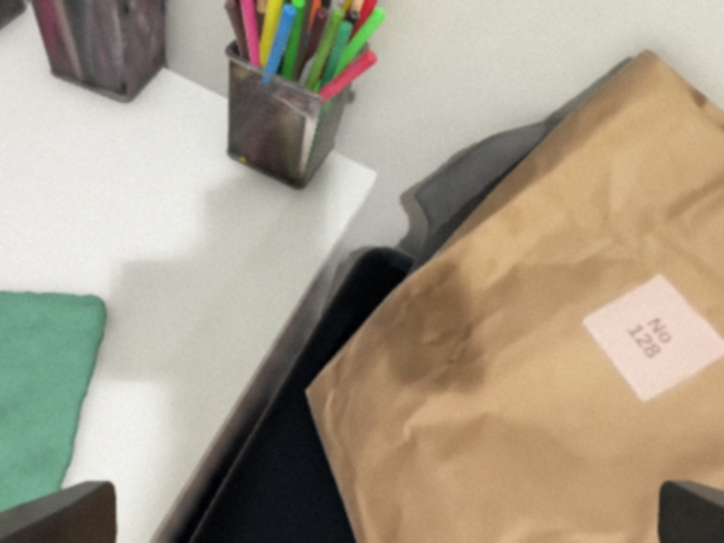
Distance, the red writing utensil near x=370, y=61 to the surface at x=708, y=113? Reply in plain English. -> Looks like 19.4 cm.
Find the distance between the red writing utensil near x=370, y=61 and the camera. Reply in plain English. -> Close to 32.4 cm.
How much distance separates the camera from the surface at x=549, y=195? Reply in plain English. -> Somewhere near 33.2 cm.
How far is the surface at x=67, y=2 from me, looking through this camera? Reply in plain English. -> I'd estimate 38.2 cm.
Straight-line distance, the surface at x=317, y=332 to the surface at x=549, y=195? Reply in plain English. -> approx 20.1 cm
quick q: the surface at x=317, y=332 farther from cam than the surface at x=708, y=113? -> Yes
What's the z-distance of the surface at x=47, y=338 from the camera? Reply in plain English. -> About 31.7 cm.
